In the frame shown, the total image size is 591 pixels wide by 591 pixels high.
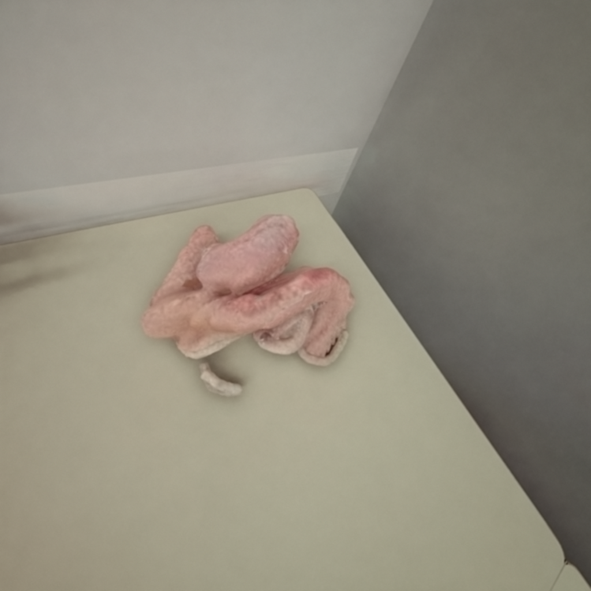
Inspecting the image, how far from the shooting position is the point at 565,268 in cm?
16.7

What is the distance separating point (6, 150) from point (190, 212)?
117 mm

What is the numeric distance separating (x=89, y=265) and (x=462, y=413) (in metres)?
0.35

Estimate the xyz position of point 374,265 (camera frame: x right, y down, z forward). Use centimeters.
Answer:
(12.3, -4.6, 33.5)

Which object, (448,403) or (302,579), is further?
(448,403)

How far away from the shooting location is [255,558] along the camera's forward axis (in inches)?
5.02

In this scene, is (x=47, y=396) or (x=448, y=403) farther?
(x=448, y=403)

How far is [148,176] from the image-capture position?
0.628 ft

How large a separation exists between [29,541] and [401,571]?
21.5 centimetres

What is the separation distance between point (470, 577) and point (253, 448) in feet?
0.54

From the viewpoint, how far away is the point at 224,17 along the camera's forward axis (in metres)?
0.14

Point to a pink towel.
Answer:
(314, 310)

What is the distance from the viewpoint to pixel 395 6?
0.560ft

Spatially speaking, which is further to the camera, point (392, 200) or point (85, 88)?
point (392, 200)

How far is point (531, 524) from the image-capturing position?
0.16 m

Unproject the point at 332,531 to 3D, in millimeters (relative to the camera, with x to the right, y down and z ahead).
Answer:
(24, 153, 139)

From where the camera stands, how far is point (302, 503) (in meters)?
0.14

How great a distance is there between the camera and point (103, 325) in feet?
0.54
